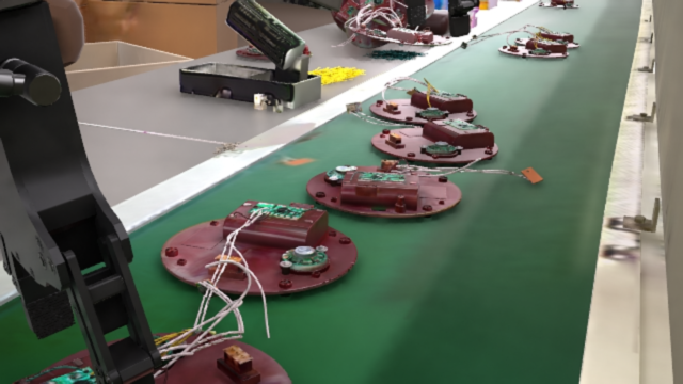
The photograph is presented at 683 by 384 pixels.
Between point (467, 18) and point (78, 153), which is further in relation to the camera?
point (467, 18)

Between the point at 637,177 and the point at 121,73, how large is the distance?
1.58 meters

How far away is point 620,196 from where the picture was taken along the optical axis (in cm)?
63.8

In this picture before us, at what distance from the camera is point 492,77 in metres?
1.19

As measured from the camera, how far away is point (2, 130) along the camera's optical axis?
249mm

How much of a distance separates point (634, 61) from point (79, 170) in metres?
1.24

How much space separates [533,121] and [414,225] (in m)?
0.40

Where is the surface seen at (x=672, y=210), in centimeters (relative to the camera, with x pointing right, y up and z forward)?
(22.6, -1.3, 53.4)

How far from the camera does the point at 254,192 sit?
25.07 inches

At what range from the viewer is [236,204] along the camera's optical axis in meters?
0.61

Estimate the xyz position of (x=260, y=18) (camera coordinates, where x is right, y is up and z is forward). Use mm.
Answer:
(-96, 207, 937)

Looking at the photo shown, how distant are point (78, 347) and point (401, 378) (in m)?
0.16

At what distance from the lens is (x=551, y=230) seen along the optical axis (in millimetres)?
579

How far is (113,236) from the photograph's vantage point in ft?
0.85

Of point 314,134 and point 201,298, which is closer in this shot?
point 201,298

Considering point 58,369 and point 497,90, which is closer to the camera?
point 58,369

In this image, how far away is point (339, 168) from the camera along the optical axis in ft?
2.14

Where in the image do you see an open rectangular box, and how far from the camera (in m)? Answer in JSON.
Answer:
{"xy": [248, 25], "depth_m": 0.935}
